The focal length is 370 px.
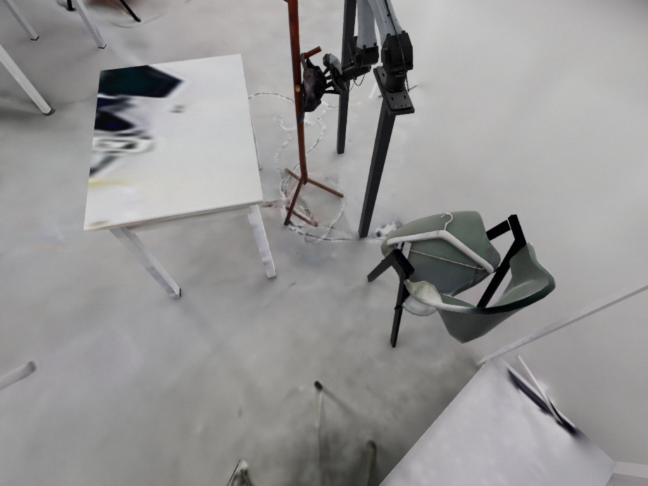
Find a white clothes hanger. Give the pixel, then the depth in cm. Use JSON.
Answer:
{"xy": [456, 242], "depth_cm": 151.7}

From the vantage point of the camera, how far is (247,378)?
1725 millimetres

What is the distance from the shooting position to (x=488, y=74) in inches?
105.80

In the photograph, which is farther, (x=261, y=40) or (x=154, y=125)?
(x=261, y=40)

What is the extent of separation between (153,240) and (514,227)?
1802 mm

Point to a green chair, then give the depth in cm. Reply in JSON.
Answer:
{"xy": [423, 289], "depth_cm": 124.5}

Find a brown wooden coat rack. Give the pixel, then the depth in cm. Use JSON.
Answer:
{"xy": [305, 177], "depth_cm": 198.8}

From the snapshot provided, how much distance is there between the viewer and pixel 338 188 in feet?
7.281

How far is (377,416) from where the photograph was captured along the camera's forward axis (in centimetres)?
165.6

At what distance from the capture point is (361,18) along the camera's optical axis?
122.4cm

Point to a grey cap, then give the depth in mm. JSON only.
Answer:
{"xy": [318, 82], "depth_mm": 1418}

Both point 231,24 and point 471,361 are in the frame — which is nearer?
point 471,361

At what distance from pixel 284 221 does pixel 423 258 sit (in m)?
0.893

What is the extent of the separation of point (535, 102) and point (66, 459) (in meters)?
3.360

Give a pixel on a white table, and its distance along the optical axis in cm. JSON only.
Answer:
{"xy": [183, 122], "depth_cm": 145.6}

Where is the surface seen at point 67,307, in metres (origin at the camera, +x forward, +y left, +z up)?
(1.875, 1.313, -0.329)

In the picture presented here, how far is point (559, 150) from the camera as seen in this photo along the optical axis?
2366mm

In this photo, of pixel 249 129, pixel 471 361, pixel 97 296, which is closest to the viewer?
pixel 249 129

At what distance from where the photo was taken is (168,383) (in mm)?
1714

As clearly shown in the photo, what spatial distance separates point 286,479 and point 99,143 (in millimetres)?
1552

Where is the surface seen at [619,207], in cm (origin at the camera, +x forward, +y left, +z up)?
(217.4, -175.1, 21.2)

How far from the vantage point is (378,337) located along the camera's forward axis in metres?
1.816
